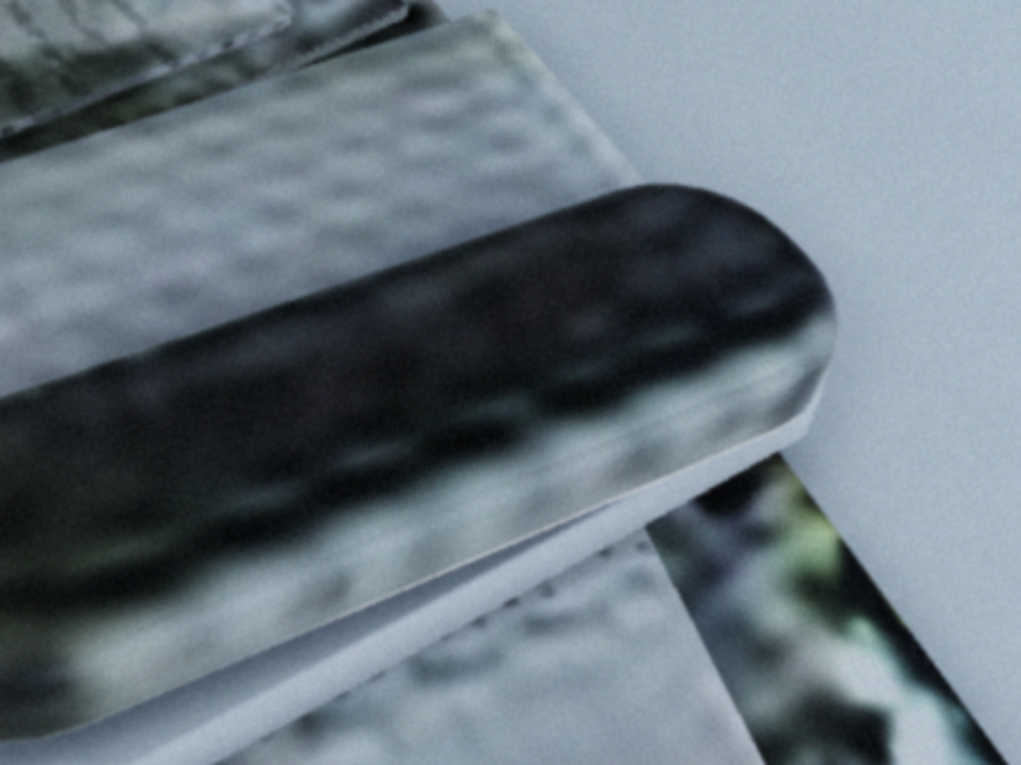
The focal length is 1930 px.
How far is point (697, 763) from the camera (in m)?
0.227
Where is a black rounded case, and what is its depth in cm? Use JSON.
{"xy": [246, 466], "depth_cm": 22.2}
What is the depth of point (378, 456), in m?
0.226
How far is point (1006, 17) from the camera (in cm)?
36.3
